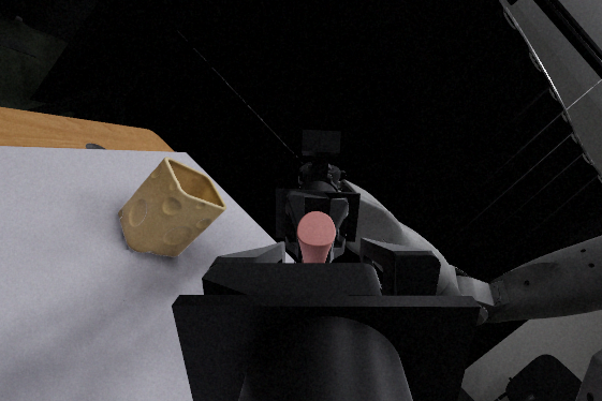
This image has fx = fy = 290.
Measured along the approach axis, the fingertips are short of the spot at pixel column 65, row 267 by 2.8 in.
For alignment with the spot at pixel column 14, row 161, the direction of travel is left.
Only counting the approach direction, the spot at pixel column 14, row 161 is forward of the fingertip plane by 6.0 in.
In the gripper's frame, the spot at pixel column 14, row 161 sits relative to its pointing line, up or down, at 1.3 in up.
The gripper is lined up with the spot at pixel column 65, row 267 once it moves 10.1 in to the left and 2.3 in down.
